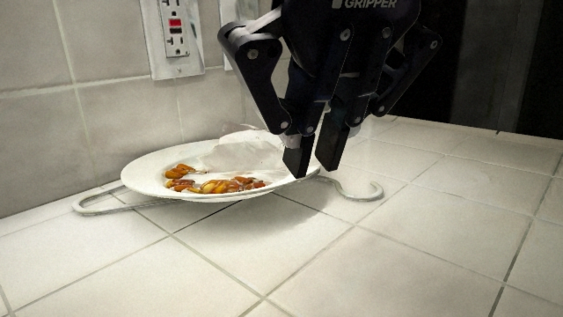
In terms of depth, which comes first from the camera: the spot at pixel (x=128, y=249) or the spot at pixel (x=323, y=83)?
It's the spot at pixel (x=323, y=83).

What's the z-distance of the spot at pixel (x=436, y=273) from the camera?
Looks like 23.7 centimeters.

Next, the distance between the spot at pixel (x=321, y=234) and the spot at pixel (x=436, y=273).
Around 8.9 centimeters, point to point.

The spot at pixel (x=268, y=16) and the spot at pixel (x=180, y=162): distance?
That's roughly 28.5 centimeters.

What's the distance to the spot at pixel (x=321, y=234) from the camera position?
About 28.5 centimeters.

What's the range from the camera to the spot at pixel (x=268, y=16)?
Approximately 16.4 centimeters.

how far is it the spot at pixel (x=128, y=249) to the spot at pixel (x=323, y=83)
It comes to 20.3 centimeters.

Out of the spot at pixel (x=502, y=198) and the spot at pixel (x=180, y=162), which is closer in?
The spot at pixel (x=502, y=198), it seems.

